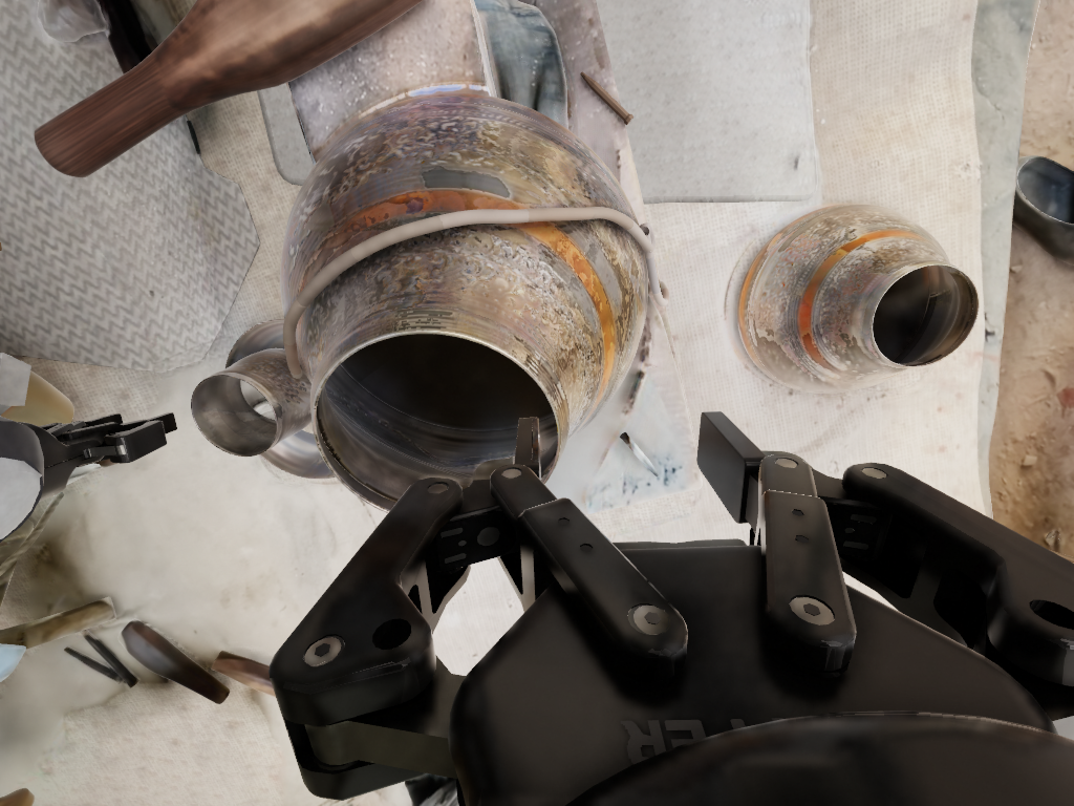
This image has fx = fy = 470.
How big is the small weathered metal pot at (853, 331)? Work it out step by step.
Actual size ≈ 23.3 cm
Opposite edges: (820, 207), (884, 381)
Apparent size = √((884 − 820)² + (381 − 207)²) = 185 px
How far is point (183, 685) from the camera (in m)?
0.860
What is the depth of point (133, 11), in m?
0.609
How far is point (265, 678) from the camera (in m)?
0.840
